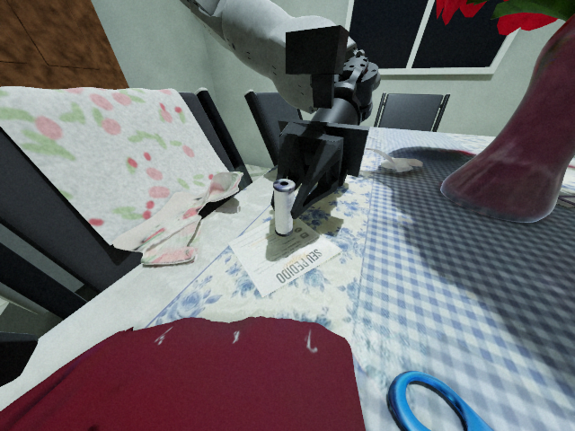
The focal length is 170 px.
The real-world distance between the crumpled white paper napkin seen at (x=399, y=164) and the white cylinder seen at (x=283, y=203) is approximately 0.351 metres.
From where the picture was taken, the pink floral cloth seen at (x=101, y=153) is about 0.211 metres away.
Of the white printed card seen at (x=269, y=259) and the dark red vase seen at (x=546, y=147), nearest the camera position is the white printed card.
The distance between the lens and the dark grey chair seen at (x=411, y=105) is 1.050 metres.
